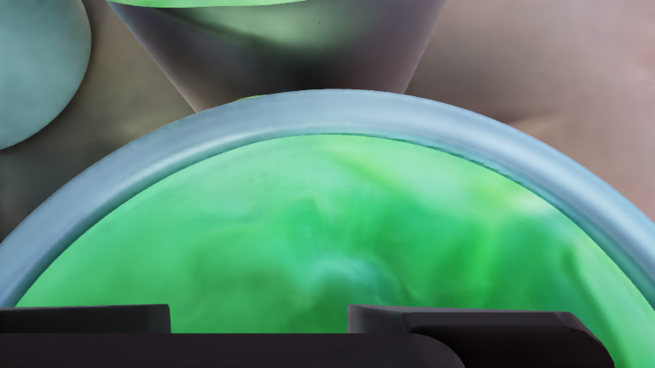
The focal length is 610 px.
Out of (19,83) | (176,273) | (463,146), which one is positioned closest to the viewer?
(463,146)

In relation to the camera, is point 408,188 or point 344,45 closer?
point 408,188

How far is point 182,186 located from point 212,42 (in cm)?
10.6

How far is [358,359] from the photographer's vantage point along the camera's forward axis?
0.171 ft

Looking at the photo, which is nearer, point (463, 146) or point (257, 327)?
point (463, 146)

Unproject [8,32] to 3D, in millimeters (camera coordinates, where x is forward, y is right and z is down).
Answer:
(403, -213, -101)

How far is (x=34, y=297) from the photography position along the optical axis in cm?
19.4

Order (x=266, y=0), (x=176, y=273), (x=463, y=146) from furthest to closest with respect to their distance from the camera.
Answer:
(x=176, y=273) → (x=266, y=0) → (x=463, y=146)

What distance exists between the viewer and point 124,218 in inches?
7.97

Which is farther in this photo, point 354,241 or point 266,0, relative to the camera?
point 354,241

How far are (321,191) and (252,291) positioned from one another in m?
0.13

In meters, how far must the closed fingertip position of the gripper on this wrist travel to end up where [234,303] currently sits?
0.22

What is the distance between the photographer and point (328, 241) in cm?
29.3

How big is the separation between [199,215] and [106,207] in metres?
0.04

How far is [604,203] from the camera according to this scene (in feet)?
0.62

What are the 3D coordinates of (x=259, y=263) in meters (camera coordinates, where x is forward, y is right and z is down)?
(0.321, -0.036, 0.042)

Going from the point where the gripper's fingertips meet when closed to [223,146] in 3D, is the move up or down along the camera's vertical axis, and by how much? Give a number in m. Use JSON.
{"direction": "up", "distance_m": 0.046}

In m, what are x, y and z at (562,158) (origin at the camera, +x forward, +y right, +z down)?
(0.193, 0.075, -0.008)

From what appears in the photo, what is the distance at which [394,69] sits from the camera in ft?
1.23

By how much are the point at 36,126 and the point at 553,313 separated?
0.52m

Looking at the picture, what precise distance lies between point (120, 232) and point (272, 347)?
165 mm

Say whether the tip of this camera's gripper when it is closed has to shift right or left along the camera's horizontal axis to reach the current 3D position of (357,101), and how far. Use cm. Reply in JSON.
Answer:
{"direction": "right", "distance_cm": 2.5}

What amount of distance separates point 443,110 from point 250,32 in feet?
0.37

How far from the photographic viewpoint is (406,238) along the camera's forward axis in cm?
26.8

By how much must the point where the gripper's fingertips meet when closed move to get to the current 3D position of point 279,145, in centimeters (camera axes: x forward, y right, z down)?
(7.1, -0.1, -4.7)

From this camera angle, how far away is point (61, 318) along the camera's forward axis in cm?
8.4

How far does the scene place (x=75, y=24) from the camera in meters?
0.49
